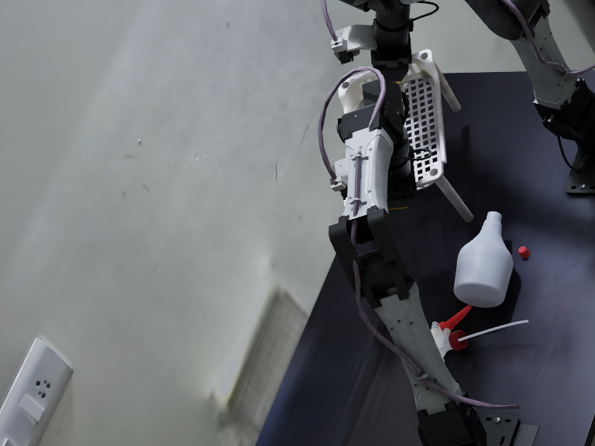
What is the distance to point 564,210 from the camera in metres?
3.298

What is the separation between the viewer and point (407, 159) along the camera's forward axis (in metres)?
3.089

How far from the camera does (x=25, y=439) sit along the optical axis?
9.511ft

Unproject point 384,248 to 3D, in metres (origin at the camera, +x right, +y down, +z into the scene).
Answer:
(0.126, 0.036, 2.899)

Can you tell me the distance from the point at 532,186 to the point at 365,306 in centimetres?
34.7

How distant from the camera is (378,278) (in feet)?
9.588

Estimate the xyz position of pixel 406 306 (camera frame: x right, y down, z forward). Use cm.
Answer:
(15.9, 12.2, 292.8)

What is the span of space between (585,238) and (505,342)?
0.714ft

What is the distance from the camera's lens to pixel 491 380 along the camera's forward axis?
124.58 inches

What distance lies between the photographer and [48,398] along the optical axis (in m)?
2.935

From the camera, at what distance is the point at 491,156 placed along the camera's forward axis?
3.455 metres

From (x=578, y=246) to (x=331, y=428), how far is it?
0.500 meters

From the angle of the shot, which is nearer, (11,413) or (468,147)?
(11,413)

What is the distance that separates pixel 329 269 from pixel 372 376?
27.0 cm

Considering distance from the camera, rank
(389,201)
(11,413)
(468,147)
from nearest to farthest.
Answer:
(11,413) → (389,201) → (468,147)

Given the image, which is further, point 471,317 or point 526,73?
point 526,73

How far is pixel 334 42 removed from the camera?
3346 mm
